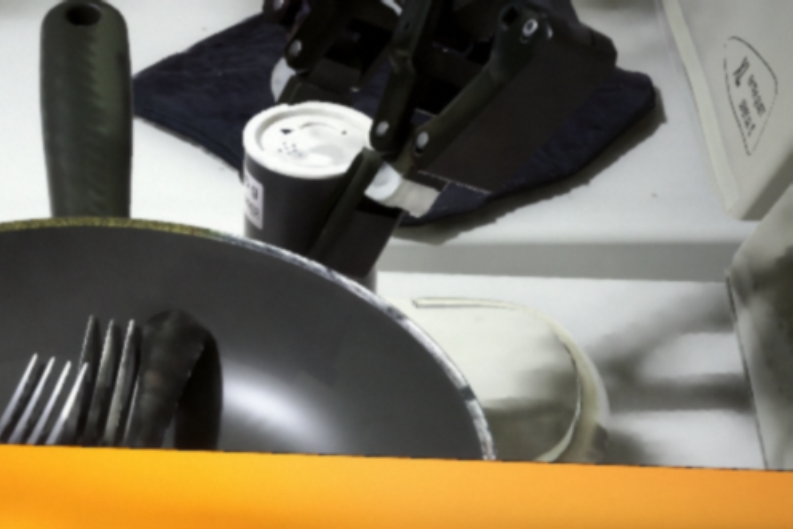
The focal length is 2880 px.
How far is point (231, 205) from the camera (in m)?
1.067
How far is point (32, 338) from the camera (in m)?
0.797
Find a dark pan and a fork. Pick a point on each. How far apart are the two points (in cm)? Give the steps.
Dark pan: at (77, 125), depth: about 86.6 cm
Fork: at (103, 373), depth: about 79.0 cm
Difference across the image: about 7.4 cm
Depth difference = 86.6 - 79.0 = 7.6 cm
Distance = sqrt(difference across the image^2 + depth difference^2) = sqrt(7.4^2 + 7.6^2) = 10.6 cm
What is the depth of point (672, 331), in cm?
100.3
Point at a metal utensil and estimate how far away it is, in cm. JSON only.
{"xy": [170, 357], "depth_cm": 78.1}
